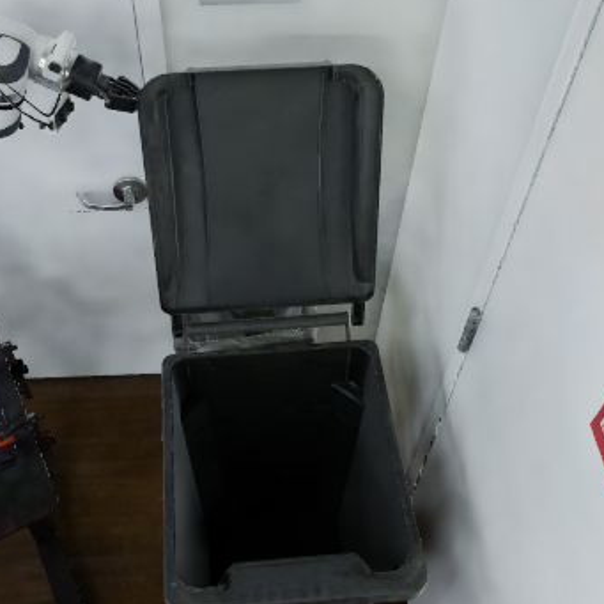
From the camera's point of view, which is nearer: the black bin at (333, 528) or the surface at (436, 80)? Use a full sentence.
Between the black bin at (333, 528) and the surface at (436, 80), the one that comes first in depth is the surface at (436, 80).

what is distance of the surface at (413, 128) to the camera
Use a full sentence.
Measured from the camera, the surface at (413, 128) is 1.85 m away.

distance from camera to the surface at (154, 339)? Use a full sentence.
In camera coordinates, the surface at (154, 339) has a depth of 2.44 m.

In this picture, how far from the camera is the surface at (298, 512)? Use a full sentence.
From where the picture was taken, the surface at (298, 512) is about 2.34 m away.

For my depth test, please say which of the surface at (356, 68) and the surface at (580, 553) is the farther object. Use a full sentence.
Out of the surface at (356, 68) and the surface at (580, 553), the one further from the camera is the surface at (356, 68).

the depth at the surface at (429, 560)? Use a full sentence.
The surface at (429, 560) has a depth from the camera of 1.92 m.

